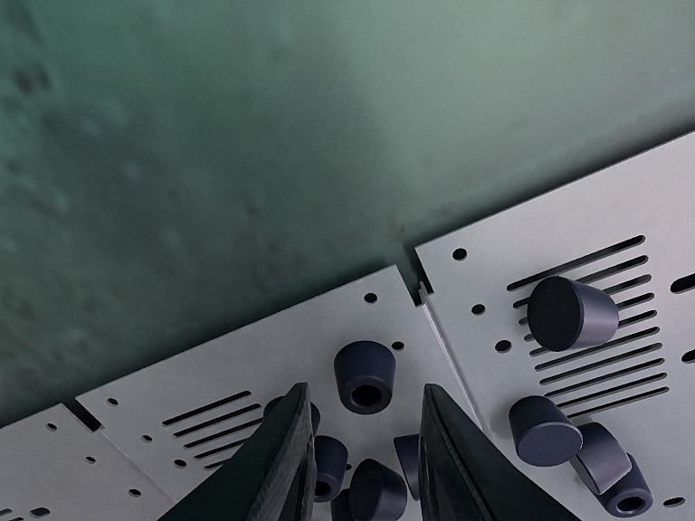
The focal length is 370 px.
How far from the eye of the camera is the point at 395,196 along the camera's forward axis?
0.323 ft

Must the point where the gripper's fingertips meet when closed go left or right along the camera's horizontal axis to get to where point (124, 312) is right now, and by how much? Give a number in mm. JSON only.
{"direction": "left", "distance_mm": 73}

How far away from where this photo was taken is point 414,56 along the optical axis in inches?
3.32

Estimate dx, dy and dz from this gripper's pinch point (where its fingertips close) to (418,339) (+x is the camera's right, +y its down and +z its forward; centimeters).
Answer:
(1.6, -1.5, 1.1)

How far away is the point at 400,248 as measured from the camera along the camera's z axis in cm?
10.5

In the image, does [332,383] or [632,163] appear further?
[332,383]

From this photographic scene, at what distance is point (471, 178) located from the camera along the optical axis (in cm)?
9.6

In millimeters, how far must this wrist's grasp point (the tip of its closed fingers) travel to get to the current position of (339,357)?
15

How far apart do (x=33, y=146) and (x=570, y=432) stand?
6.33 inches

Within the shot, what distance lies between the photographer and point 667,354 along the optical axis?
0.107 meters

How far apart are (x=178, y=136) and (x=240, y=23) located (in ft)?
0.099

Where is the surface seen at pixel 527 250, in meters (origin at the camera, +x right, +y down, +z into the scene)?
(0.045, -0.003, 0.094)

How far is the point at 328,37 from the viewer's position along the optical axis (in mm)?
83

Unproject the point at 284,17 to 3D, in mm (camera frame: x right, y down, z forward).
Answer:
(-14, -53, 82)

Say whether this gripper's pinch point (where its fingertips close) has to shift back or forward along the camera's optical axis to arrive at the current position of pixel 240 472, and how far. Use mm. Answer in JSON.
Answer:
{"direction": "back", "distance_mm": 37}

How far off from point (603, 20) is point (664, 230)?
5.1 cm

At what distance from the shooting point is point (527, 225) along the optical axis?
3.60 inches

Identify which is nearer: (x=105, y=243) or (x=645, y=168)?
(x=645, y=168)

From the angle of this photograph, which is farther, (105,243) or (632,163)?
(105,243)

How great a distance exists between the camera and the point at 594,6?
3.15 inches

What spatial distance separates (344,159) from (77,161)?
6.8cm

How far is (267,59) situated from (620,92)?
0.082 m

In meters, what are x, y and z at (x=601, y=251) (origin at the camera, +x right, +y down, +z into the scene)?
(0.071, -0.002, 0.104)

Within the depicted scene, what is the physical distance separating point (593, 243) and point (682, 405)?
68mm

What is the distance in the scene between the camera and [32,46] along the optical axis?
0.085 meters
